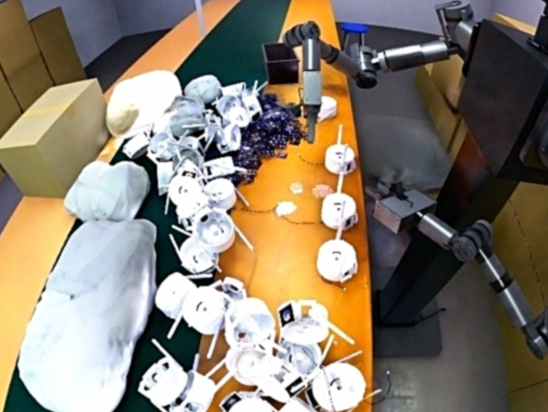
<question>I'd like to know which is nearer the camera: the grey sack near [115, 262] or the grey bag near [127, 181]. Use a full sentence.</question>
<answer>Between the grey sack near [115, 262] and the grey bag near [127, 181], the one more in the foreground is the grey sack.</answer>
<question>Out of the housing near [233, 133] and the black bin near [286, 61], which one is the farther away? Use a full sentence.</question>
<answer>From the camera's viewpoint, the farther of the housing near [233, 133] and the black bin near [286, 61] is the black bin.</answer>
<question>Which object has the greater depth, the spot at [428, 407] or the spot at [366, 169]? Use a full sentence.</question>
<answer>Out of the spot at [428, 407] and the spot at [366, 169], the one further from the camera is the spot at [366, 169].</answer>
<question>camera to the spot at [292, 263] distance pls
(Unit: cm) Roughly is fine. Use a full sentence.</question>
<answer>The distance from the camera to the spot at [292, 263] comes out to 81 centimetres.</answer>
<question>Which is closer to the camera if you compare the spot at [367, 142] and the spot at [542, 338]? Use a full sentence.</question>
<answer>Of the spot at [367, 142] and the spot at [542, 338], the shallower in depth is the spot at [542, 338].</answer>
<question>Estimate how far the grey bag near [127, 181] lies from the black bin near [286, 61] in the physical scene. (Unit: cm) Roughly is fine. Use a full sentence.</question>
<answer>As the crow flies, the black bin near [286, 61] to the grey bag near [127, 181] is 91 centimetres.</answer>
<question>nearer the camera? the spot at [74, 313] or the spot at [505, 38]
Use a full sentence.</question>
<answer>Of the spot at [74, 313] and the spot at [505, 38], the shallower in depth is the spot at [505, 38].</answer>
